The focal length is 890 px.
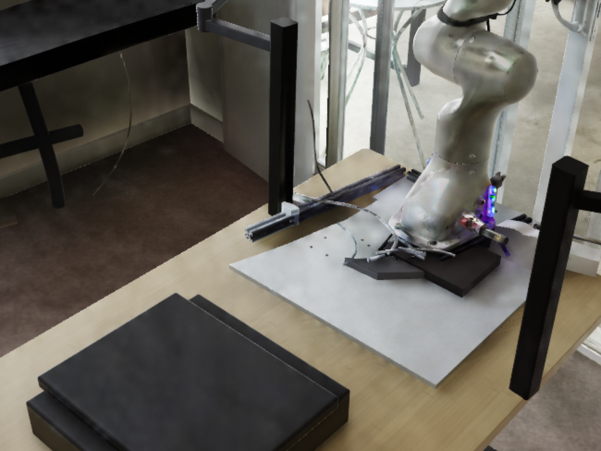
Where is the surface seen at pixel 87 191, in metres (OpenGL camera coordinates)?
(-0.764, 0.122, -3.251)

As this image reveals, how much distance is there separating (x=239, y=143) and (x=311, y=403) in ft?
6.91

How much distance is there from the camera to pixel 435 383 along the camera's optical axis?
144.8 cm

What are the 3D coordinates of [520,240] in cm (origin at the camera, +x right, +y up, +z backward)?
(42.2, -3.0, -169.3)

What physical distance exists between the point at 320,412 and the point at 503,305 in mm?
485

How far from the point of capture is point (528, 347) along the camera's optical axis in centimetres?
137.9

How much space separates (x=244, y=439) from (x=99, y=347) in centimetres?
29.6

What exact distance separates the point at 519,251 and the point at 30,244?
6.052ft

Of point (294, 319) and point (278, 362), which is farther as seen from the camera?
point (294, 319)

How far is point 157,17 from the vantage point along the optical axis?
2744 mm

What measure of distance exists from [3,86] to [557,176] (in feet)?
5.89

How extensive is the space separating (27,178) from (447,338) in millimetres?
2134

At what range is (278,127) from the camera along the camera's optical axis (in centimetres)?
172.5

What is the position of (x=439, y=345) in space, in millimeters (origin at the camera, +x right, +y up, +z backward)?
(239, -206, -1524)

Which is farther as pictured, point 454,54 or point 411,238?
point 411,238

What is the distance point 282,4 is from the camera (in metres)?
2.78

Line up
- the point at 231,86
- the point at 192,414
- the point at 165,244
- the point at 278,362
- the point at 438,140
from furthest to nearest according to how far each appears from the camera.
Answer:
1. the point at 231,86
2. the point at 165,244
3. the point at 438,140
4. the point at 278,362
5. the point at 192,414

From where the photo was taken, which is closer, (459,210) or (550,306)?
(550,306)

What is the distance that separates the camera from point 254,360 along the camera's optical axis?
137.4cm

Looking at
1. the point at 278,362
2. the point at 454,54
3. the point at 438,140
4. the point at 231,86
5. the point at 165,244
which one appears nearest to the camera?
the point at 278,362

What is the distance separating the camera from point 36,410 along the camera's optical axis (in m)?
1.32

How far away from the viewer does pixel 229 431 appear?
125.9 centimetres

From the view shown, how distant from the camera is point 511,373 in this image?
4.706ft
